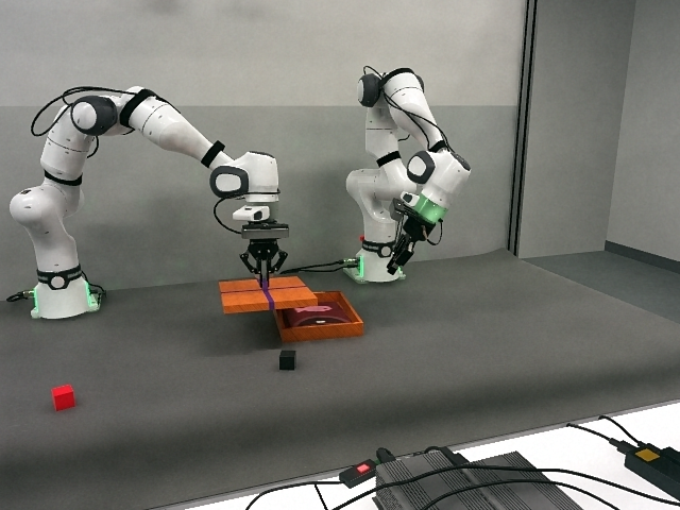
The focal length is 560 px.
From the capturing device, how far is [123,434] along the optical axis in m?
1.10

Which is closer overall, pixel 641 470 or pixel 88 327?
pixel 641 470

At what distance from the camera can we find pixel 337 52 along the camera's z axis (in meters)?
2.03

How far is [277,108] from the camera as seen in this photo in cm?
201.1

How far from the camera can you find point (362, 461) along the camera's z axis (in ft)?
3.35

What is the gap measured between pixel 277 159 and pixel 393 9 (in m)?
0.69

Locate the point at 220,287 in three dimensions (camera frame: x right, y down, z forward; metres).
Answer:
(-0.341, 0.092, 1.608)

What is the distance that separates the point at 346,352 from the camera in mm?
1471

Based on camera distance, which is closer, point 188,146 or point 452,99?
point 188,146

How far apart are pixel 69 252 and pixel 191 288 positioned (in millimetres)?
437

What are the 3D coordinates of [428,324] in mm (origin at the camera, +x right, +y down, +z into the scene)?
(260, 204, 1656)

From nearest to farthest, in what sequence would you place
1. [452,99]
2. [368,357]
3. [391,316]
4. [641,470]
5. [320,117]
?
[641,470]
[368,357]
[391,316]
[320,117]
[452,99]

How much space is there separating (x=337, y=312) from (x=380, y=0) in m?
1.16

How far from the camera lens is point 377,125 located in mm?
1879

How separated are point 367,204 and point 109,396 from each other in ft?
3.47

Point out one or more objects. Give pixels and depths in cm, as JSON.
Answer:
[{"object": "box", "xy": [312, 335], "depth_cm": 154.0}, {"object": "red cube", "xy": [61, 395], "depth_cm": 118.3}, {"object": "lid", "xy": [244, 295], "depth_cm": 149.7}]

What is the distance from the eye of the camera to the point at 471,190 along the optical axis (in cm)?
234.8

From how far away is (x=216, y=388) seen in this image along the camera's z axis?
1.28 m
